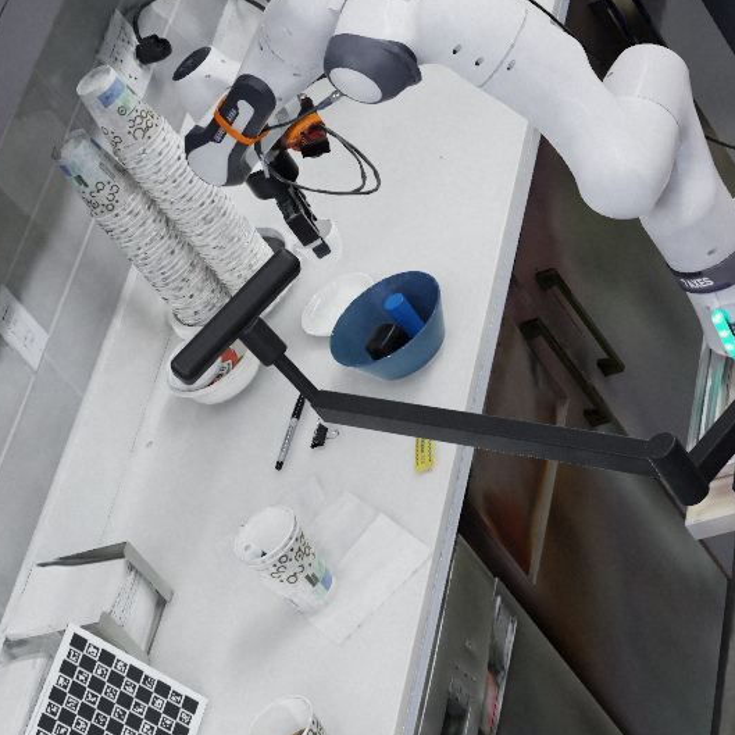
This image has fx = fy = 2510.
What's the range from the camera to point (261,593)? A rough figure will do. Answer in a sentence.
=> It's roughly 3.3 m from the lens.
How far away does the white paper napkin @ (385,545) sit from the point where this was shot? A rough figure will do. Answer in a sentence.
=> The depth is 3.2 m.
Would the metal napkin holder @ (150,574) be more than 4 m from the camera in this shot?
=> No
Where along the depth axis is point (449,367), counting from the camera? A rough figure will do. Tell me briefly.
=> About 3.4 m from the camera.
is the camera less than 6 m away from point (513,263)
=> Yes
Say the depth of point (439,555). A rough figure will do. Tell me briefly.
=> Looks like 3.1 m.
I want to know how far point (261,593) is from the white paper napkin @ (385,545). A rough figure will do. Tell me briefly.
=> Close to 0.2 m.
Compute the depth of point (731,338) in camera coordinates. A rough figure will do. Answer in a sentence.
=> I'd say 3.1 m.
